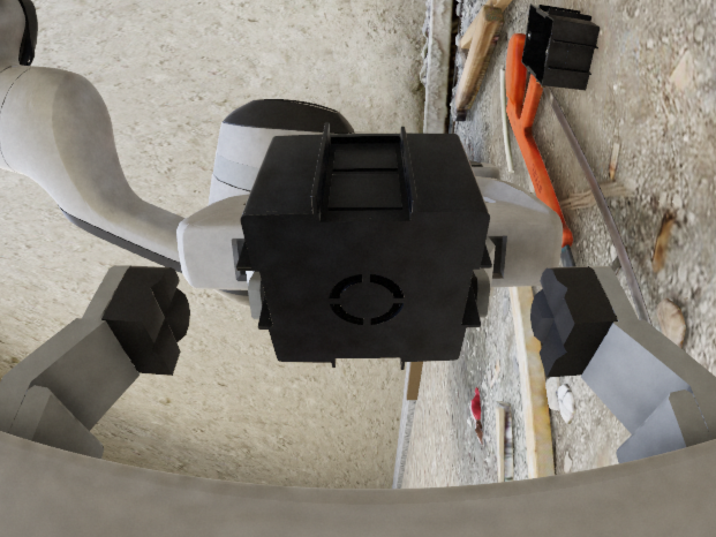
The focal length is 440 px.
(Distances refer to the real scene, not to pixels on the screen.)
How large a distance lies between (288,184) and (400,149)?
0.041 metres

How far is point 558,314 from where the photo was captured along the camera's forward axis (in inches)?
3.06

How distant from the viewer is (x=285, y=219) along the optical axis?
10.8cm

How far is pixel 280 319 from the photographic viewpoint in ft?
0.444

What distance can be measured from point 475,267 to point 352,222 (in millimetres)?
37

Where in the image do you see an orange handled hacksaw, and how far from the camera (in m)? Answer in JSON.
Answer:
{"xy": [517, 78], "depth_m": 0.477}

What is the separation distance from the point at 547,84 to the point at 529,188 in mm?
176

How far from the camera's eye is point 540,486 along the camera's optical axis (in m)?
0.043

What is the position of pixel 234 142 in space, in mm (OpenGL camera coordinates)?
(-95, 95, -314)

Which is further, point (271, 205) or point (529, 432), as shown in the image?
point (529, 432)

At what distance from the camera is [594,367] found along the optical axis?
0.254 feet

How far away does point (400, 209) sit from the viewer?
0.366 ft

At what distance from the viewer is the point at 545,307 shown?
0.284 ft

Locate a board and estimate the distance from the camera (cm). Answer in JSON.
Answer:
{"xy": [505, 430], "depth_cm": 55.8}

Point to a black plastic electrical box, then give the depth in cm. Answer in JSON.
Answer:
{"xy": [413, 250], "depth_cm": 11.5}

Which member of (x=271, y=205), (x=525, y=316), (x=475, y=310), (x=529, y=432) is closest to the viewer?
(x=271, y=205)

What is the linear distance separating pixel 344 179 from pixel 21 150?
1.168 feet

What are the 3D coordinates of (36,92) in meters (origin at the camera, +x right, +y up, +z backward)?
(-0.285, 0.149, -0.289)

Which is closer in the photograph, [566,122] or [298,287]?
[298,287]

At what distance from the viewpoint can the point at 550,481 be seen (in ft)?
0.144
